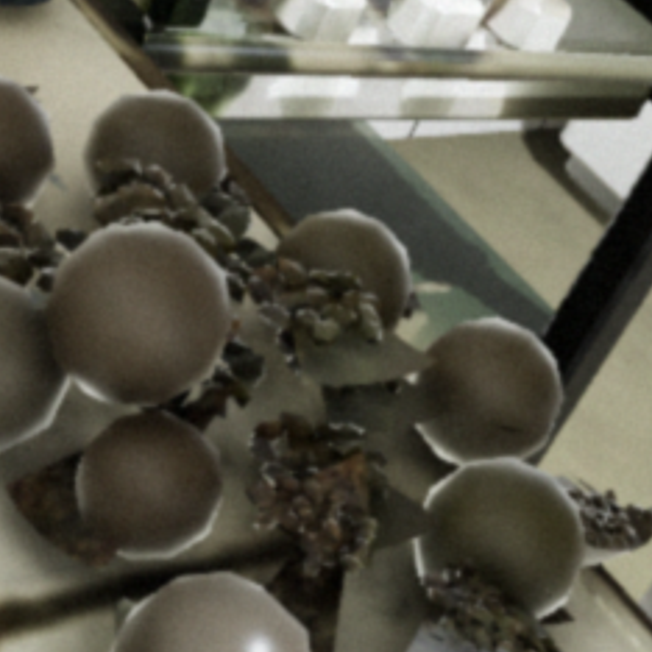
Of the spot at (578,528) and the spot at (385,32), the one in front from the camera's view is the spot at (578,528).
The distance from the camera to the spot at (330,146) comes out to 1140 millimeters.
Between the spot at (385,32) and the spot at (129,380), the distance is 496 millimeters.
